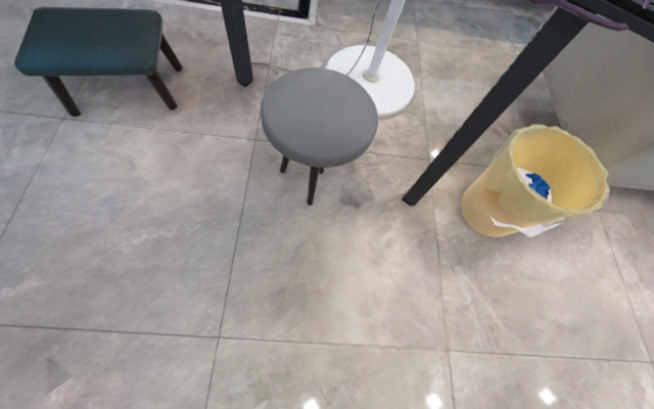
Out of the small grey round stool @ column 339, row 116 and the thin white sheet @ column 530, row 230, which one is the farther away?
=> the thin white sheet
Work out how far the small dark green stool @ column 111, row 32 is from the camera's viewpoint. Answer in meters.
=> 0.849 meters
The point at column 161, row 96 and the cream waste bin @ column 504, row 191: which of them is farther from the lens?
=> the point at column 161, row 96
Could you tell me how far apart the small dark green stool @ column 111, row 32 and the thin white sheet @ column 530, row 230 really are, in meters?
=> 1.311 meters
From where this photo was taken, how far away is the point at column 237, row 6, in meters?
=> 0.821 meters
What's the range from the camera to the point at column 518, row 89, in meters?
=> 0.499 meters
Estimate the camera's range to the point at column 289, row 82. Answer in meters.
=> 0.711 meters
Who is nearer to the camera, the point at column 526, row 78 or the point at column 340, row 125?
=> the point at column 526, row 78
